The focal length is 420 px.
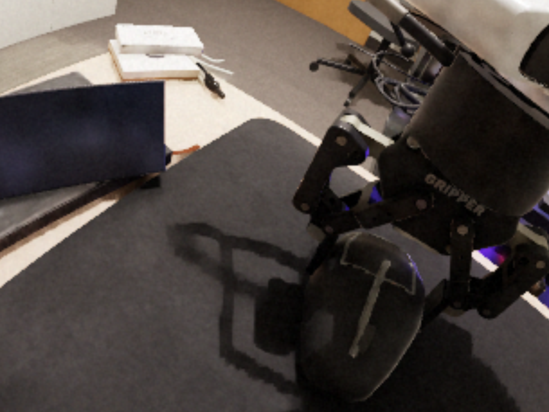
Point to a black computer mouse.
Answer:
(380, 324)

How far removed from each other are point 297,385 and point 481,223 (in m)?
0.134

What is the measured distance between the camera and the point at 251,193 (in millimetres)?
325

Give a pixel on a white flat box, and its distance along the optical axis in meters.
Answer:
(123,62), 0.388 meters

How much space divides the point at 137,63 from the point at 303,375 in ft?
1.076

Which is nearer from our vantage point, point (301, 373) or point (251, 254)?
point (301, 373)

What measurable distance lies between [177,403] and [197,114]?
265mm

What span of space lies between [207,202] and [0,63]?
1858 millimetres

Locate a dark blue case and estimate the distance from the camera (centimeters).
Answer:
[51,128], 23.8 centimeters

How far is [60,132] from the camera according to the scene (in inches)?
9.54

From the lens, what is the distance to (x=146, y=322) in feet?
0.728

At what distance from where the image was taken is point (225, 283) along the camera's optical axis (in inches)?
10.19

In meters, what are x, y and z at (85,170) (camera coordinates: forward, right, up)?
(0.260, -0.124, 0.026)

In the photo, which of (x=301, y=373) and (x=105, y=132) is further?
(x=105, y=132)

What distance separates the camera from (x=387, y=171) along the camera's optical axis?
0.675ft

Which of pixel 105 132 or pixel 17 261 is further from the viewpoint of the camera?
pixel 105 132

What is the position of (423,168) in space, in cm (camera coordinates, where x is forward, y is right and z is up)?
(19.7, 7.2, 1.9)

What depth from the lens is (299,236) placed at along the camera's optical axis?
30.9cm

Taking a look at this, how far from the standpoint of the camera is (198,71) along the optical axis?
0.420 m

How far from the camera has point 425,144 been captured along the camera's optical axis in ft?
0.579
